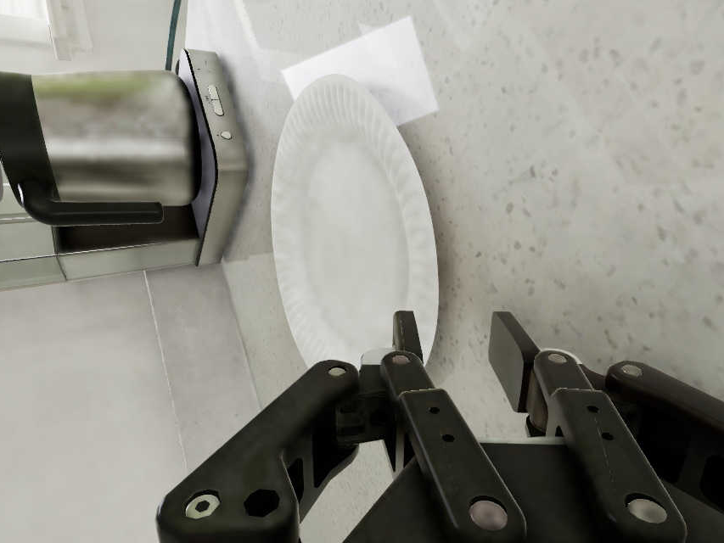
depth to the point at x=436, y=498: 0.070 metres
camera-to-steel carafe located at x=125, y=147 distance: 0.432 metres
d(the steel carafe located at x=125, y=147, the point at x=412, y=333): 0.414 metres
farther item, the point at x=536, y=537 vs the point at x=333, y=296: the point at x=333, y=296
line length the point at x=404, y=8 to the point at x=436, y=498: 0.221 metres
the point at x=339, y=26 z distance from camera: 0.264 metres
